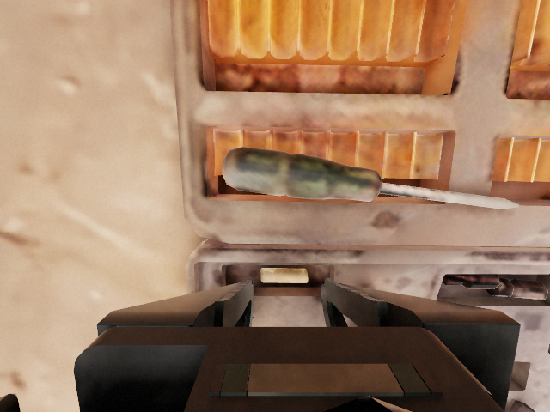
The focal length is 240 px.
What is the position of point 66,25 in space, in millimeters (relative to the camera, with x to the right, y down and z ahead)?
(-108, -94, 122)

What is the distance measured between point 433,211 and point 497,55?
0.07 meters

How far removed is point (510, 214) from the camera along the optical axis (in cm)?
11.2

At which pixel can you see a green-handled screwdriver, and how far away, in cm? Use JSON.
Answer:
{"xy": [250, 169], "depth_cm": 9.6}

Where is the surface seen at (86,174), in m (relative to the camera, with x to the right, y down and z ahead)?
(-0.109, -0.018, 0.136)

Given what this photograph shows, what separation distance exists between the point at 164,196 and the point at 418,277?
0.15m

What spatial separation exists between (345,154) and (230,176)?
61 mm

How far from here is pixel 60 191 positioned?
138 mm

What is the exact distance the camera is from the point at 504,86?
4.01 inches

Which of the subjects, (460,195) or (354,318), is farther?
(460,195)

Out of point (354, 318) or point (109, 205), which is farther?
point (109, 205)

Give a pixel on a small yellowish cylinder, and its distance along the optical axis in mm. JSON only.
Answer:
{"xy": [292, 275], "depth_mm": 135}

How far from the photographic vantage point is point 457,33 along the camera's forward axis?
0.10 metres

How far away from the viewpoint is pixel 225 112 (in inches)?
4.06

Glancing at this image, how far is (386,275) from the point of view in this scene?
0.434 feet

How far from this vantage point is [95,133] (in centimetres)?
13.2

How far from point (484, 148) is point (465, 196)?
24mm

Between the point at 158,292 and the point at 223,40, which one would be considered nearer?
the point at 223,40

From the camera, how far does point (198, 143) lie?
0.346 feet
